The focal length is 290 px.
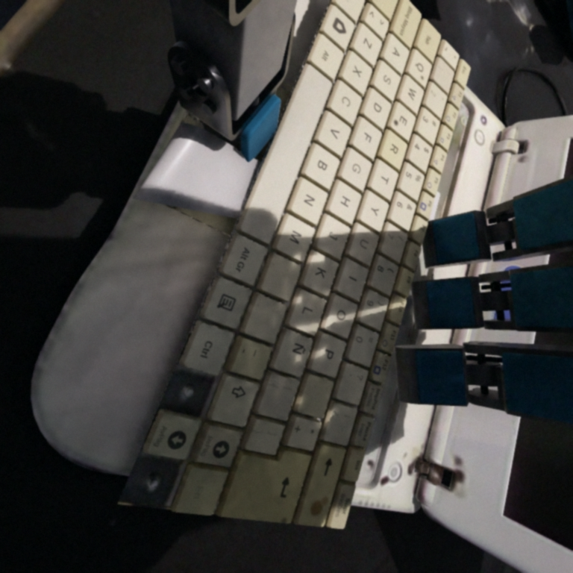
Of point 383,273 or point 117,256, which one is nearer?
point 117,256

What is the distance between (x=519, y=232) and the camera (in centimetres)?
12.5

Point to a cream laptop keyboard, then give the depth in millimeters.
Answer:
[383, 140], 139 millimeters

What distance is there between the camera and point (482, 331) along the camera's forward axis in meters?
0.18

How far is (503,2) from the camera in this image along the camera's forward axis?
271 millimetres

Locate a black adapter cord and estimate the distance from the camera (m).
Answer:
[503,103], 0.257 m

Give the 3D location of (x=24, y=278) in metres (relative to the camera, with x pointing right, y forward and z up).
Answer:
(-0.102, 0.113, 0.003)

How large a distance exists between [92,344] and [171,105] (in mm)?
114

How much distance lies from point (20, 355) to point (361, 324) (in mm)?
139

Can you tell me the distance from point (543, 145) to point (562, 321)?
0.515 feet

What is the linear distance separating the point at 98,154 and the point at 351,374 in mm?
145

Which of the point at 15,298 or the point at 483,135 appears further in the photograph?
the point at 483,135

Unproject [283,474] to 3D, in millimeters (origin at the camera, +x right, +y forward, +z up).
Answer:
(-1, 111, -72)

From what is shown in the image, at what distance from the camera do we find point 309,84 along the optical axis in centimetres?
12.3

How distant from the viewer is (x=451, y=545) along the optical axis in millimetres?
220

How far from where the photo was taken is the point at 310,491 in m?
0.12

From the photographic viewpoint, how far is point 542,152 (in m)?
0.19

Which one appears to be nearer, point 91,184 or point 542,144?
point 91,184

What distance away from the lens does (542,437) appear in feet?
0.49
